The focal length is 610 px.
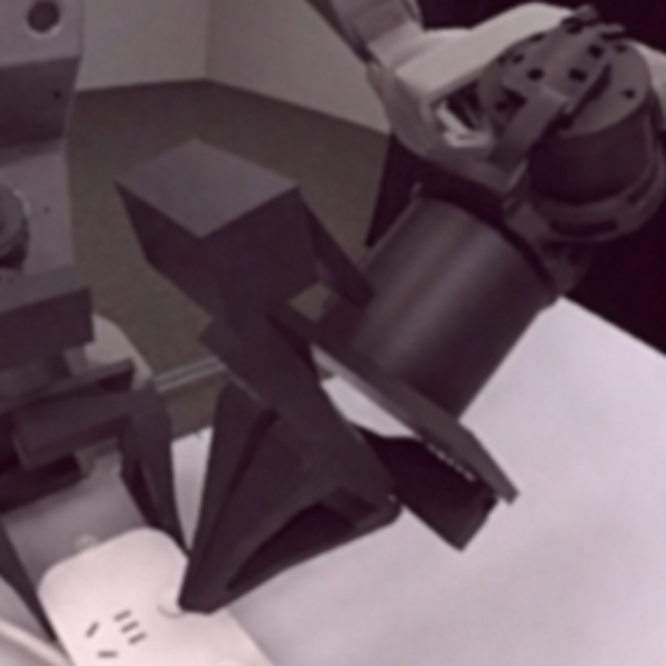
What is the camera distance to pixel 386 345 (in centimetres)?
17.2

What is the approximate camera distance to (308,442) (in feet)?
0.530

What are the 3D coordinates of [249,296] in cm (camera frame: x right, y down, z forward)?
(-1.6, -0.7, 11.9)

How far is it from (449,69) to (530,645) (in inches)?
10.72

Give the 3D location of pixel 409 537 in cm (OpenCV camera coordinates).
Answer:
(4.2, 11.0, 31.8)

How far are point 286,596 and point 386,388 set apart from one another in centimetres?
16.7

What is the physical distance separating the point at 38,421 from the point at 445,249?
18.7cm

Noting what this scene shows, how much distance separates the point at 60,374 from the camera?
273mm

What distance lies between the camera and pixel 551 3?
153.0 cm

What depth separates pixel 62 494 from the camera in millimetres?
313

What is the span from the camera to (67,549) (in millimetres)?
282

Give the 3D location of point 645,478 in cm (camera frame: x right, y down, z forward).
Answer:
(21.7, 9.7, 37.7)

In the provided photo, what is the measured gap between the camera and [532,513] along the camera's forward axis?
341 millimetres

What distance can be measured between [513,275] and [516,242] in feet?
0.035

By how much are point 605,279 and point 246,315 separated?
1.716 metres

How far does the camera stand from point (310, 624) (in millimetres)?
264

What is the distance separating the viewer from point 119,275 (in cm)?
192.7
